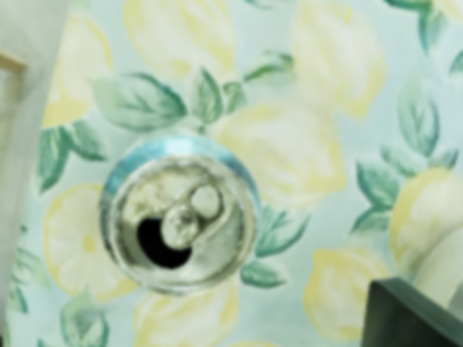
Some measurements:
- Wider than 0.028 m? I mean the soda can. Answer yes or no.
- yes
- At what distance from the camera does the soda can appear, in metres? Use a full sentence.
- The soda can lies at roughly 0.163 m from the camera.
